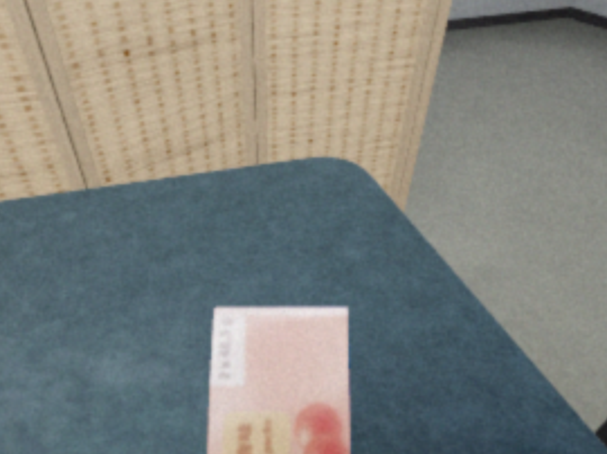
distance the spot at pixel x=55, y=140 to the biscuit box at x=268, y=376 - 94.3 centimetres.
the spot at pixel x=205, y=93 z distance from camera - 116.3 centimetres.
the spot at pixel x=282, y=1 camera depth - 117.1 centimetres.
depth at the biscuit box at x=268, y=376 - 15.4 centimetres.
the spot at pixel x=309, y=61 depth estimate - 127.6 centimetres.
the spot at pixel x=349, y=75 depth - 133.9 centimetres.
